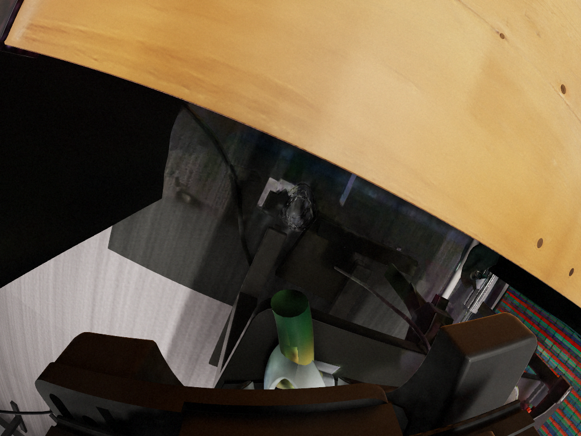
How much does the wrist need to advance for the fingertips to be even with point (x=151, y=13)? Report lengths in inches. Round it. 2in
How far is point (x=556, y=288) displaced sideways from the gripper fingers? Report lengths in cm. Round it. 26cm right
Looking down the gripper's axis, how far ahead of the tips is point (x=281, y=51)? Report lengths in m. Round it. 0.06m
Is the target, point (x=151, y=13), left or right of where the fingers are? Left
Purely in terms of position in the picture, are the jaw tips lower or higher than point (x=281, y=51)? Lower
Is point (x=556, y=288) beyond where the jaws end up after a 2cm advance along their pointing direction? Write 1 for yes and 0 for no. 1
